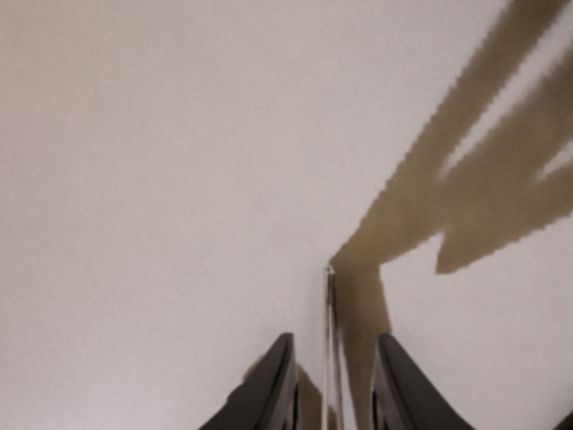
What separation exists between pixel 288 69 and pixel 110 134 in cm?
5.4

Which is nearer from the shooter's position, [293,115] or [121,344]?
[293,115]

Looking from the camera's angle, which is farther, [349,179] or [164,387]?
[164,387]

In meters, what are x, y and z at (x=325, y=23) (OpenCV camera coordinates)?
(0.011, -0.051, 0.092)

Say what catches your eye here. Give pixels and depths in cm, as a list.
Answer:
- metal tweezers [327, 289]: 9.8 cm

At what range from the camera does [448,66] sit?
0.291 ft

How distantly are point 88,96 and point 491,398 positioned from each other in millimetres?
154

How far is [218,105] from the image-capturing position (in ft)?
0.331

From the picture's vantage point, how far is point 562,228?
0.093 m

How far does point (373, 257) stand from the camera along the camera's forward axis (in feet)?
0.340

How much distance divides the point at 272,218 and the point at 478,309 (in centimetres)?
7.0

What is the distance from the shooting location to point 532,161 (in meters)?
0.090

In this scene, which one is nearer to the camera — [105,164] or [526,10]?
[526,10]

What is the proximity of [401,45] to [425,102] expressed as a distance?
0.016 metres

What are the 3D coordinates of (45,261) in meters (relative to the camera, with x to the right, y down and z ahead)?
(-0.073, 0.015, 0.120)

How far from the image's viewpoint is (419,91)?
0.300 feet

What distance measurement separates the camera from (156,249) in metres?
0.114

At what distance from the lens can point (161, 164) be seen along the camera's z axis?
10.7 centimetres
